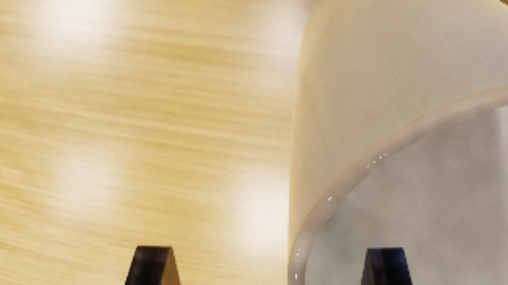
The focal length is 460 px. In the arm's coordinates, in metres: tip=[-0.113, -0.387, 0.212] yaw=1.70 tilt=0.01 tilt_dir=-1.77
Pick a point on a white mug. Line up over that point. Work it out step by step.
White mug: pixel (379, 93)
Spot straight below the gripper: (278, 50)
Error right in the image ≈ 0.020 m
Error up in the image ≈ 0.038 m (measured parallel to the ground, though from here the point appears below the landing spot)
Image right, in the arm's axes = (cos(yaw), sin(yaw)) = (cos(1.70), sin(1.70)) = (-0.129, 0.992)
Image up, in the arm's axes = (-sin(yaw), cos(yaw)) = (-0.992, -0.129)
Move = error right · image right + error up · image up = 0.020 · (-0.129, 0.992) + 0.038 · (-0.992, -0.129) = (-0.040, 0.015) m
Goal = tip + move = (-0.113, -0.387) + (-0.040, 0.015) = (-0.153, -0.372) m
Length of the move = √((-0.040)² + 0.015²) = 0.043 m
Lined up already (within 0.02 m)? 0.043 ≥ 0.02, so no
